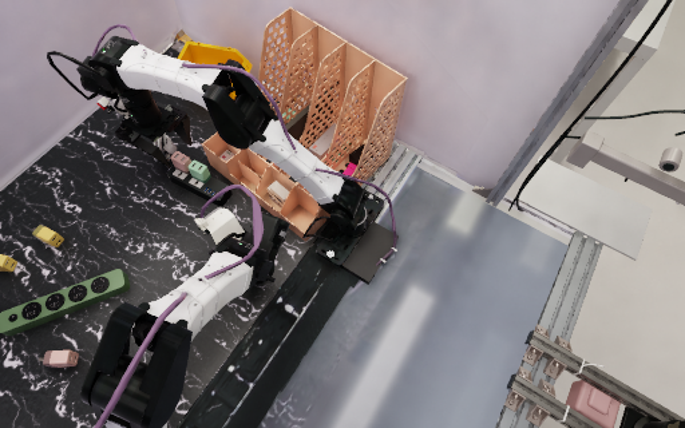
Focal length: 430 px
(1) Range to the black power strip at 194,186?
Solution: 101.5 cm
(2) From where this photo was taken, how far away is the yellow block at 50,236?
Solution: 93.0 cm
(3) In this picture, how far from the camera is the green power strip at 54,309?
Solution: 86.6 cm
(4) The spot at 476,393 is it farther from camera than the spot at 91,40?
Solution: no
